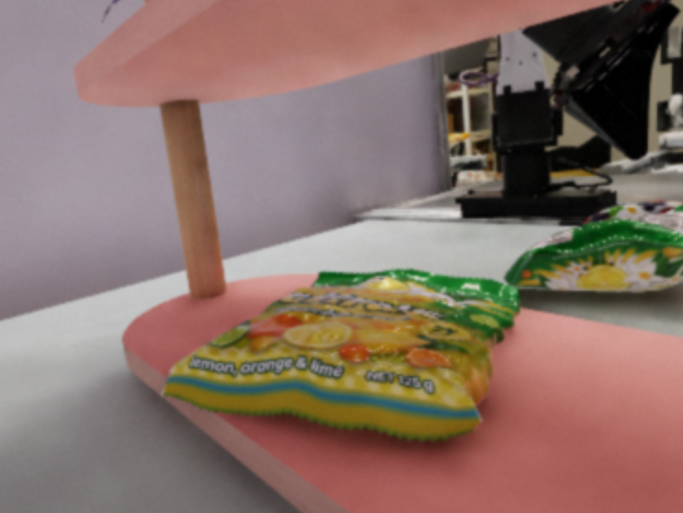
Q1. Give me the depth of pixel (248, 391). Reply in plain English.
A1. I'd estimate 20.9 cm.

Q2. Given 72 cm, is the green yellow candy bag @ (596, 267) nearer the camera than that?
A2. yes

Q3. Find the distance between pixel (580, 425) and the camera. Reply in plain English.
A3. Estimated at 18.6 cm.

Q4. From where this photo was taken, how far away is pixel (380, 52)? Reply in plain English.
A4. Looks like 27.5 cm.

